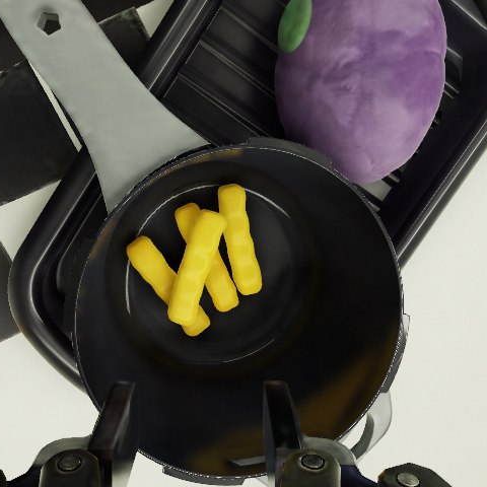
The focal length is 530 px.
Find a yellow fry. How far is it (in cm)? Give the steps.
Position in the image: (234, 195)
Edges: (228, 184), (249, 294)
Apparent size = √((249 - 228)² + (294 - 184)²) = 112 px
Real size ≈ 5.2 cm
Distance from the camera = focal length · real size / apparent size = 530 · 5.2 / 112 = 24.6 cm
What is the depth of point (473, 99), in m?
0.253
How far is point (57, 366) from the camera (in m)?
0.233
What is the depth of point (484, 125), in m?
0.240
